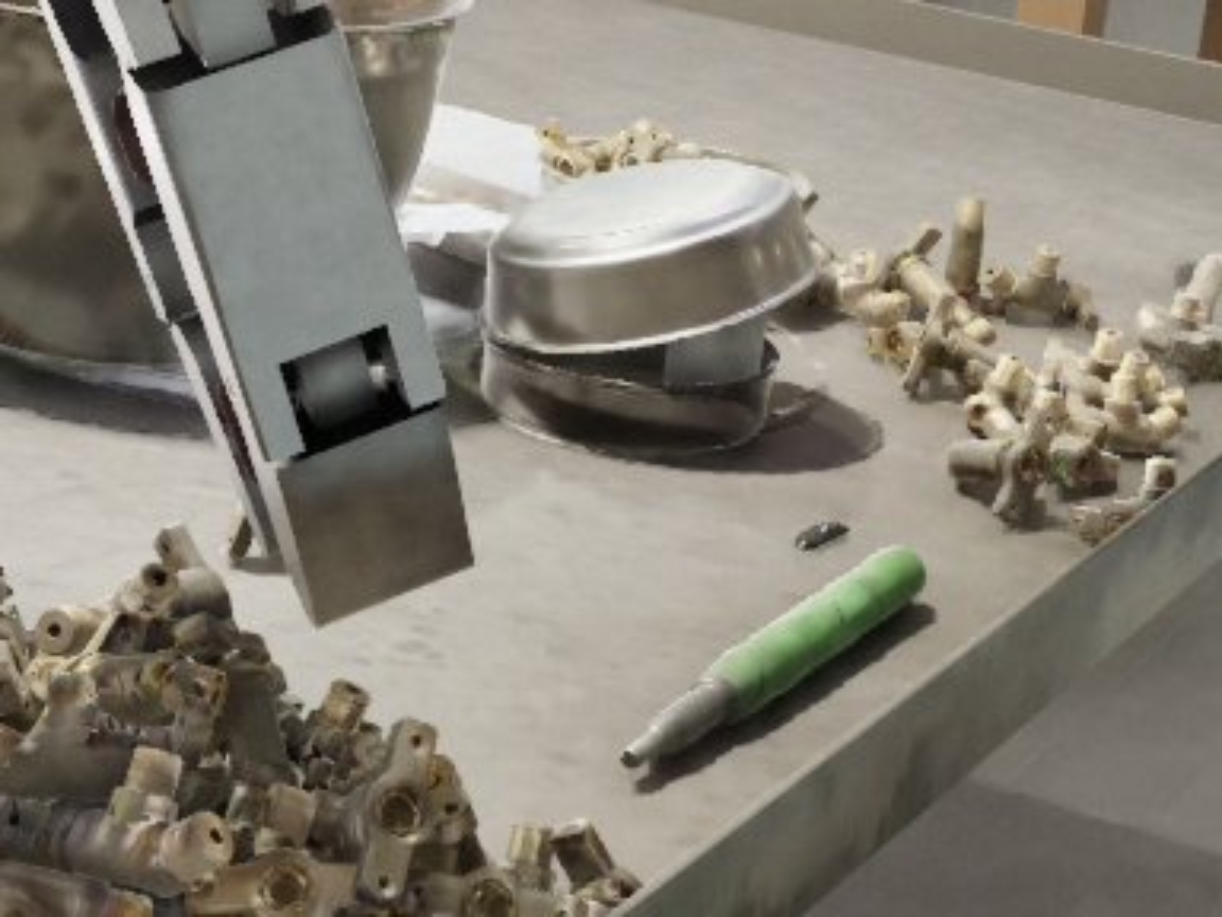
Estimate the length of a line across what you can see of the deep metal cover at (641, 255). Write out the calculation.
Physical size ≈ 9.9 cm
Edges: (487, 287), (804, 223)
Size in the image = √((804 − 487)² + (287 − 223)²) = 323 px
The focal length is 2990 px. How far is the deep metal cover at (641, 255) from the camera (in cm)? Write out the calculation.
Distance = focal length × physical size ÷ size in the image = 2990 × 9.9 ÷ 323 = 91.6 cm
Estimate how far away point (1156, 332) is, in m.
1.08
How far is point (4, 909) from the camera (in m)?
0.52
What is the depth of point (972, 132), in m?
1.44
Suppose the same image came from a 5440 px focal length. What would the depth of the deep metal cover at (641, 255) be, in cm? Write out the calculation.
Distance = focal length × physical size ÷ size in the image = 5440 × 9.9 ÷ 323 = 166.7 cm
